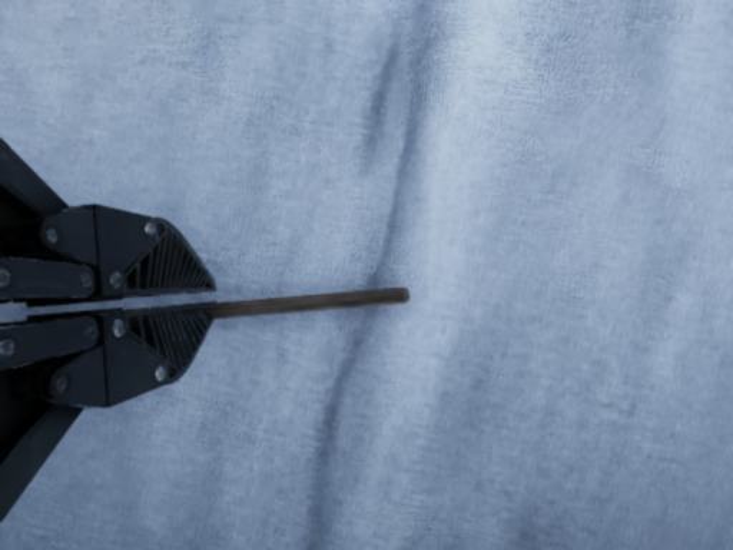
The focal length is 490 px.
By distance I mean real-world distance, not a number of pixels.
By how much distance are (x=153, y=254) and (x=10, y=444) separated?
0.067 m

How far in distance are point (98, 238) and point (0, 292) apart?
0.035 m

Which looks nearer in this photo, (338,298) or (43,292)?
(43,292)

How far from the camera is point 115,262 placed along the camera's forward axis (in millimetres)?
131

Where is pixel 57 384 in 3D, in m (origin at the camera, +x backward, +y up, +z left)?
(-0.107, -0.024, 0.068)

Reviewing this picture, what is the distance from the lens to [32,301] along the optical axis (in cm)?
12.7

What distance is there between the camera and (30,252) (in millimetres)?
108

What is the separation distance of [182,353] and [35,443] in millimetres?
60

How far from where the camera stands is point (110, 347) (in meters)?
0.127

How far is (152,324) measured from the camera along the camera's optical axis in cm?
14.7

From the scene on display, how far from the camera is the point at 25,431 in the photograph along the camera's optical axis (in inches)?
4.11

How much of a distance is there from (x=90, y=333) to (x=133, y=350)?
1.9 centimetres

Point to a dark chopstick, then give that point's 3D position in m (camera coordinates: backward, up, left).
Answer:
[331,302], at (-0.184, -0.011, 0.013)

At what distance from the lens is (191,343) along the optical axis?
172mm

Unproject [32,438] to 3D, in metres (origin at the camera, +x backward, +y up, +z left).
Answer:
(-0.105, -0.036, 0.072)

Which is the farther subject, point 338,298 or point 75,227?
point 338,298

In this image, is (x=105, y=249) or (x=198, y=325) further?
(x=198, y=325)

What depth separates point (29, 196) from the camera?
11.0cm
